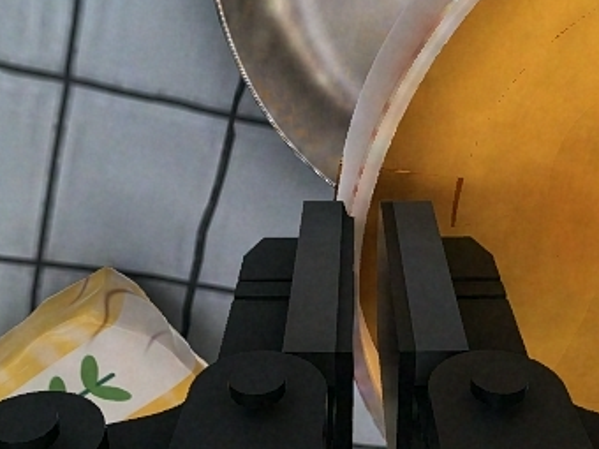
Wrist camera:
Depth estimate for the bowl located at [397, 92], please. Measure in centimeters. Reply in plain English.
Close to 10.0 centimeters.
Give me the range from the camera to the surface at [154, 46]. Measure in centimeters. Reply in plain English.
It's about 19.5 centimeters away.
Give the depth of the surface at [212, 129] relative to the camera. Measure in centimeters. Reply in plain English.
The camera is 20.6 centimeters from the surface at [212, 129].
